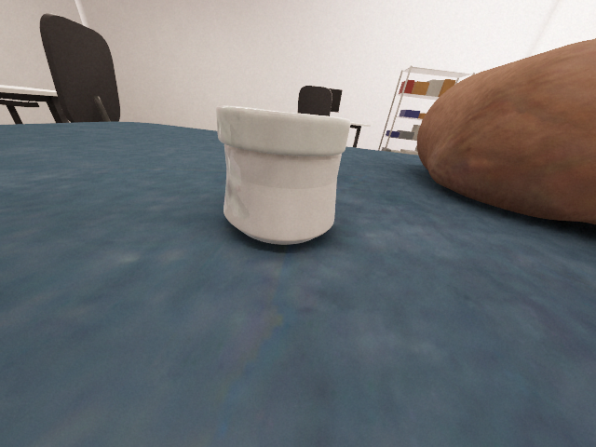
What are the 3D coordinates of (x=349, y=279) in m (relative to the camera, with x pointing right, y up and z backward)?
(0.019, -0.021, -0.071)

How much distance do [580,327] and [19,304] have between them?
16.6cm

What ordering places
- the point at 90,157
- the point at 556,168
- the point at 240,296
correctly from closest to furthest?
the point at 240,296 → the point at 556,168 → the point at 90,157

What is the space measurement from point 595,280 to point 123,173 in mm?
271

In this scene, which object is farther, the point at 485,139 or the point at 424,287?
the point at 485,139

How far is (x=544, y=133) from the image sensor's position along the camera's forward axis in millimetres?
115

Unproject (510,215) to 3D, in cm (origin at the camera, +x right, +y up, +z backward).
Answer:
(16.1, 0.6, -14.6)

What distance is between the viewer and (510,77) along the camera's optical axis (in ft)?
0.435

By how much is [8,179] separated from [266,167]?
16.7 centimetres

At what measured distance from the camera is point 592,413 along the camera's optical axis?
43mm

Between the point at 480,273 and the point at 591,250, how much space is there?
94 mm

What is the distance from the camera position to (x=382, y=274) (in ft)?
0.246

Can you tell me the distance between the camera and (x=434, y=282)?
0.243 ft

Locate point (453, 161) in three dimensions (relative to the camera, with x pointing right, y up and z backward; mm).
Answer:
(129, 51, -160)

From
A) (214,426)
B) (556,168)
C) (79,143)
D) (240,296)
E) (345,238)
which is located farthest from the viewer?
(79,143)

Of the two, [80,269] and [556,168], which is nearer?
[80,269]

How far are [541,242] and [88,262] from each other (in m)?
0.218

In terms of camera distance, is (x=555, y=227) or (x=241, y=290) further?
(x=555, y=227)

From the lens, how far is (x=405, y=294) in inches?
2.65

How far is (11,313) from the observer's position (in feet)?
0.159

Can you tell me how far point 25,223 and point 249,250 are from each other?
9.3 cm

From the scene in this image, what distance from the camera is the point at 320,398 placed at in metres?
0.040

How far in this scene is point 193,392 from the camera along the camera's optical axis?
0.039 meters
